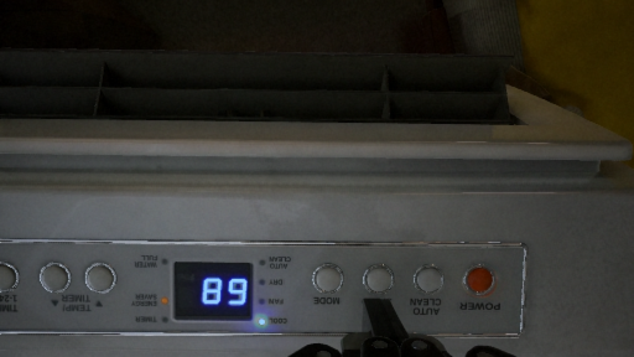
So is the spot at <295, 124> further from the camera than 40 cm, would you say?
no
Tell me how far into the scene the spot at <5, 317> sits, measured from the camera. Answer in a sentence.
Judging by eye, the spot at <5, 317> is 18 cm from the camera.
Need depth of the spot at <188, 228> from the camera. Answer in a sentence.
The camera sees the spot at <188, 228> at a depth of 18 cm.
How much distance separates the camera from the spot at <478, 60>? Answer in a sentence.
From the viewpoint of this photo, the spot at <478, 60> is 24 cm away.
